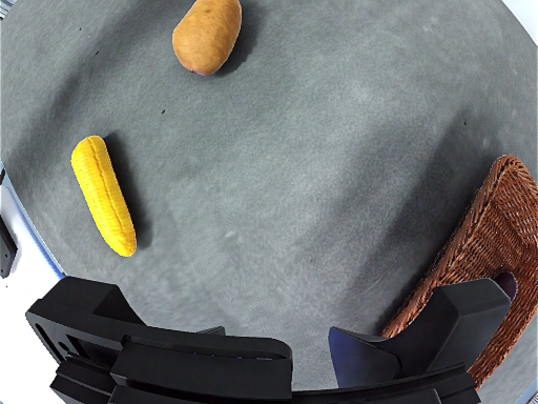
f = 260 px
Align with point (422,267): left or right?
right

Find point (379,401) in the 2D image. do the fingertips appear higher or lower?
higher

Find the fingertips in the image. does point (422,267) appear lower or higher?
higher

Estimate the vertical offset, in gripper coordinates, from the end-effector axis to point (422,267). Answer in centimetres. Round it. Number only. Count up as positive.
-3

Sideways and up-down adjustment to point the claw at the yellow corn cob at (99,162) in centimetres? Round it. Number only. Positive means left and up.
+18, +9

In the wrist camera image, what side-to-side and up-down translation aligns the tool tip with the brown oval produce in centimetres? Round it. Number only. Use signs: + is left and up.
+6, +20

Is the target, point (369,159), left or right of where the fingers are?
right

